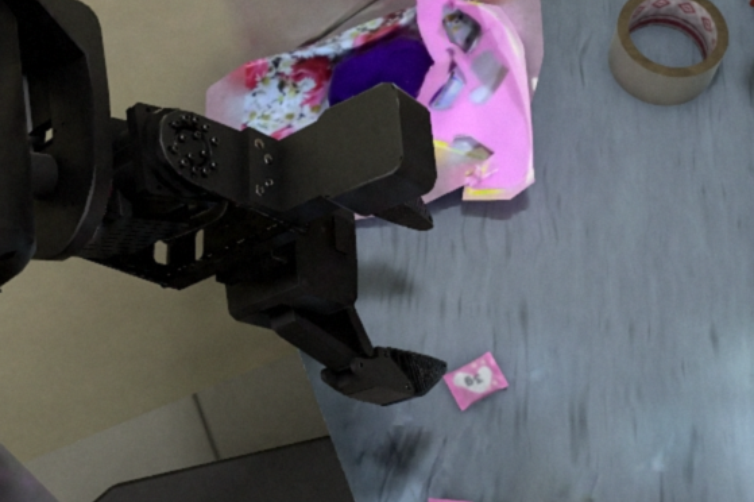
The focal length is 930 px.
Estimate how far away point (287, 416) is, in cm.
140.2
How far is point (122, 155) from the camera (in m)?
0.40
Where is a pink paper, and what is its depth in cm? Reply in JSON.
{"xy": [497, 123], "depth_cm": 73.6}
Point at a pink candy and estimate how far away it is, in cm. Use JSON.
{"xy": [467, 386], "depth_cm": 68.1}
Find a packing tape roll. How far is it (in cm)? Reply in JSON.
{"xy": [714, 30], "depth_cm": 78.3}
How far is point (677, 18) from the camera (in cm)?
81.7
